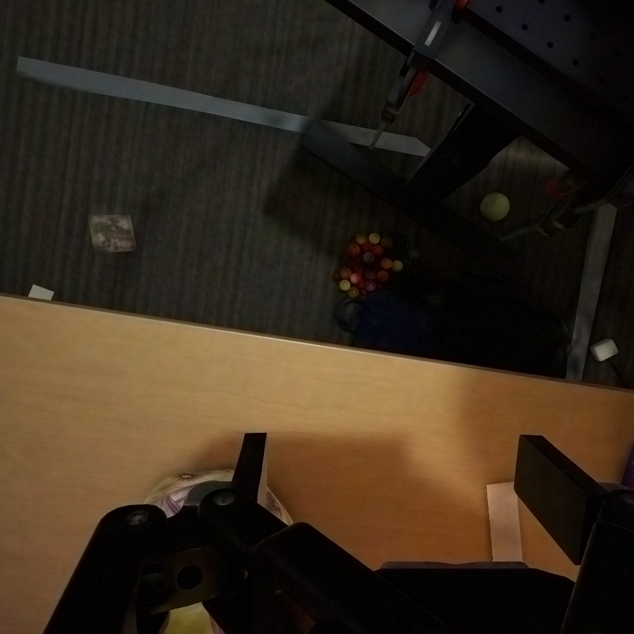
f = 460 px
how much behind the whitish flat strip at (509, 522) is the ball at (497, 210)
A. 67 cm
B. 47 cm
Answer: A
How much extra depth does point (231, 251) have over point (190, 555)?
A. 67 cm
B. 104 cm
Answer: B
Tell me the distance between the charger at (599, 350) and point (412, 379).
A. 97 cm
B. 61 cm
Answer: A
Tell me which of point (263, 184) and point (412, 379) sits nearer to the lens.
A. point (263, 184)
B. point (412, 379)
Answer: B
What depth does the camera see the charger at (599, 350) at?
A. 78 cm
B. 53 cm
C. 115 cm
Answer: C
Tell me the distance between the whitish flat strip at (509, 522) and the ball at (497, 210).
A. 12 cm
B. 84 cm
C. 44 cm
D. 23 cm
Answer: B
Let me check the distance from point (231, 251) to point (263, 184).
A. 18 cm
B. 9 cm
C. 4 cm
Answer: A
